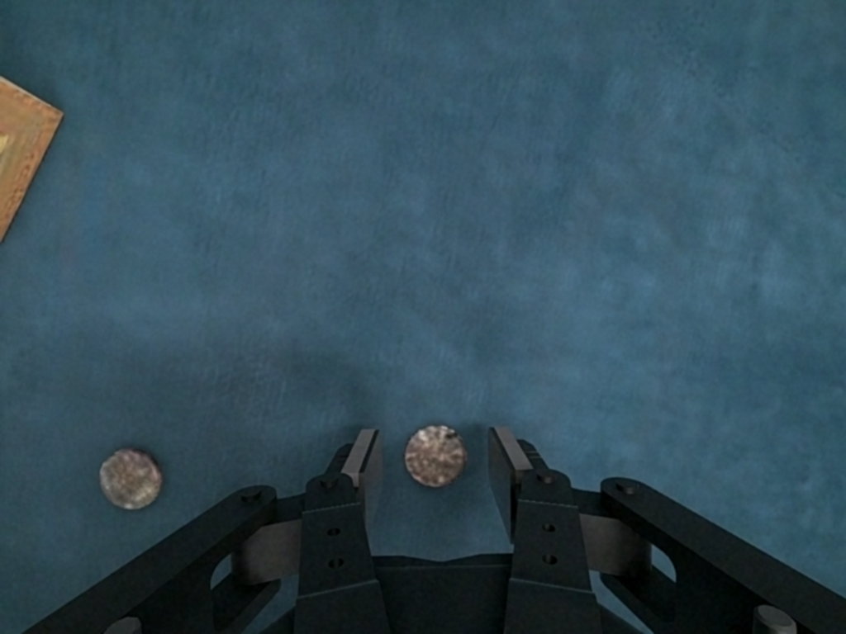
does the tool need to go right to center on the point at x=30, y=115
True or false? false
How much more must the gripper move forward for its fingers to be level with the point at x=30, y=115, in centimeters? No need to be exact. 1
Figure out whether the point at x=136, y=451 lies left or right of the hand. left
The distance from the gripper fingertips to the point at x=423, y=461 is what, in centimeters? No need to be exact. 2
